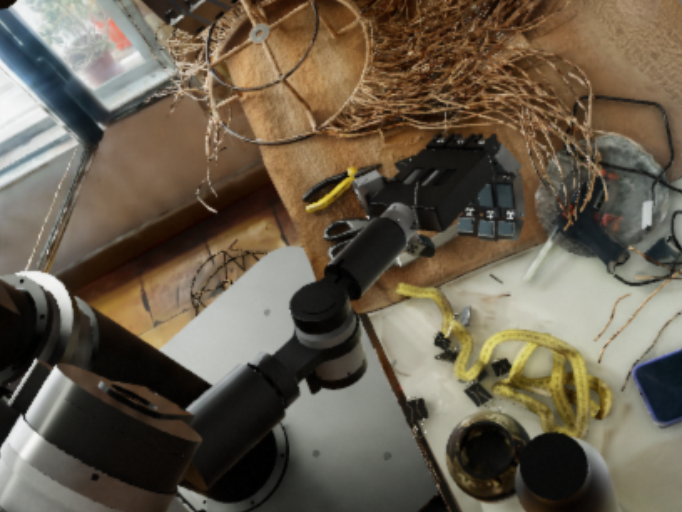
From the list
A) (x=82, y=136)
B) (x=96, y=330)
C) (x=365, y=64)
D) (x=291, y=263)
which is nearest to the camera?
(x=96, y=330)

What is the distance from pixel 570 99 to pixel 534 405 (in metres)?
0.461

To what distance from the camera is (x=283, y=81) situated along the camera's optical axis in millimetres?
1294

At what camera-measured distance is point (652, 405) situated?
99.9 cm

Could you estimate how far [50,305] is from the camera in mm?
953

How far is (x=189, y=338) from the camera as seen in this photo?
1.610 metres

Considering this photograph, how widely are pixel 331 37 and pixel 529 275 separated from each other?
0.571 meters

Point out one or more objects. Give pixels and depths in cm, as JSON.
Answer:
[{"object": "black flask", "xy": [565, 465], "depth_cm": 73.3}, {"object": "yellow tape measure", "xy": [579, 422], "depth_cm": 101.4}, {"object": "round dark pot", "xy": [490, 462], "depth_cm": 95.9}]

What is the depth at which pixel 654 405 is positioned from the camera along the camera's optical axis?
998mm

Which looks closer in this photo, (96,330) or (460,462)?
(460,462)

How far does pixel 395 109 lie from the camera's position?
1.287 m

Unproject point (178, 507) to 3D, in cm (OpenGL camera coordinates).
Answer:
(-14.7, -22.8, -78.0)

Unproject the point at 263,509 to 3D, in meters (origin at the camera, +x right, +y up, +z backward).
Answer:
(-0.127, -0.418, -1.413)

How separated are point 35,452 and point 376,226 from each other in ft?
1.801

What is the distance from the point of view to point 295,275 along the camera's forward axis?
1.592 m

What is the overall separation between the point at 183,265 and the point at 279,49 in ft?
2.912

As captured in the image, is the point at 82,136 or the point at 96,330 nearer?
the point at 96,330

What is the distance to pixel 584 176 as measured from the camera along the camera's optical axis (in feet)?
3.791
